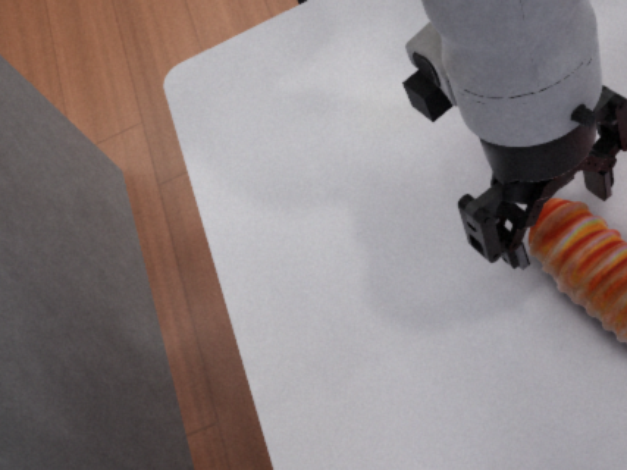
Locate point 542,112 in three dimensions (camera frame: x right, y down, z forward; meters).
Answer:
(0.130, -0.070, 0.412)

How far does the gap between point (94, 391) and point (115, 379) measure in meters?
0.087

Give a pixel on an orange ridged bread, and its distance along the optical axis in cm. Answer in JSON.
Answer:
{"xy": [621, 294], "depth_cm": 53.7}

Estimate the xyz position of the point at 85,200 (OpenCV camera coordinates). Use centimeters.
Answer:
(-46.2, -7.0, 147.9)

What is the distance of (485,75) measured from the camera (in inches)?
15.74

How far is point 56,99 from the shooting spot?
195.5 centimetres

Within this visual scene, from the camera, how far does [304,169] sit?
2.355 ft

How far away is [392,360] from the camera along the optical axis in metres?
0.610

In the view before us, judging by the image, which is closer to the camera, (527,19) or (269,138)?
(527,19)

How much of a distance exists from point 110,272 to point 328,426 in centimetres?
93.6

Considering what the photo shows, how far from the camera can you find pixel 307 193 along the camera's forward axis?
70.5 cm

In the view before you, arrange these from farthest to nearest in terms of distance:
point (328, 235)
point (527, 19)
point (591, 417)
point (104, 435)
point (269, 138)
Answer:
1. point (104, 435)
2. point (269, 138)
3. point (328, 235)
4. point (591, 417)
5. point (527, 19)

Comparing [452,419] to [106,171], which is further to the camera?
[106,171]

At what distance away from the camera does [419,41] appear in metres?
0.484

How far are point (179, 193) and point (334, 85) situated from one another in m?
1.005

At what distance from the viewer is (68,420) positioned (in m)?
1.055

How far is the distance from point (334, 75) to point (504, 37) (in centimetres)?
40.2

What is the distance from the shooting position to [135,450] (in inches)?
47.69
